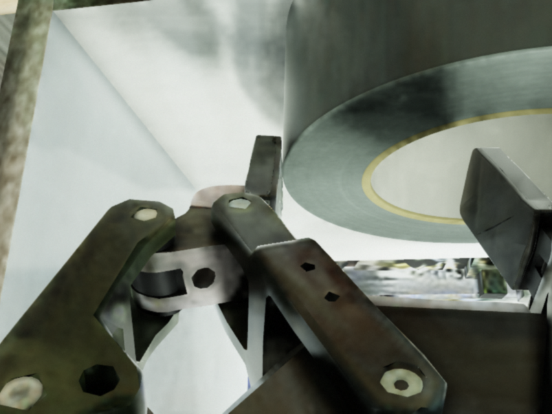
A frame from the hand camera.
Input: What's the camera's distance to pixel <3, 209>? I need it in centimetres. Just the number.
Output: 16.2
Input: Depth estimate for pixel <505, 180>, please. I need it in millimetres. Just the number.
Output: 147
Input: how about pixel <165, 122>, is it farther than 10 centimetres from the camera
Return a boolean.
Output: True
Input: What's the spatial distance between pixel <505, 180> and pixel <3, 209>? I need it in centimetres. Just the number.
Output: 12.9
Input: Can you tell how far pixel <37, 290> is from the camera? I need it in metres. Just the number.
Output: 0.169
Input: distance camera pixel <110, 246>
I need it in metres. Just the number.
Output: 0.109
